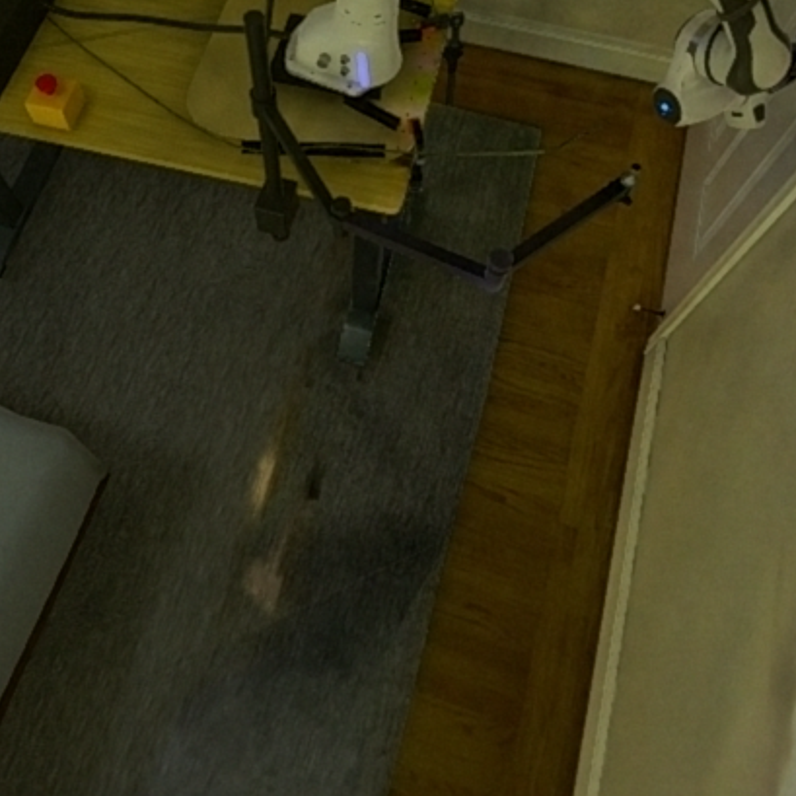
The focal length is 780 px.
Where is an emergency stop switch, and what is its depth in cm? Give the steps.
Position in the image: (45, 98)
Endpoints: (49, 126), (61, 78)
Apparent span = √((61 - 49)² + (126 - 78)²) = 49 px
Real span ≈ 9.4 cm
Depth = focal length · real span / apparent span = 780 · 9.4 / 49 = 149.6 cm
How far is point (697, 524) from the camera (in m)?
1.467
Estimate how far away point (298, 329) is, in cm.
218.3
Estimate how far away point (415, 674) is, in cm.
179.0
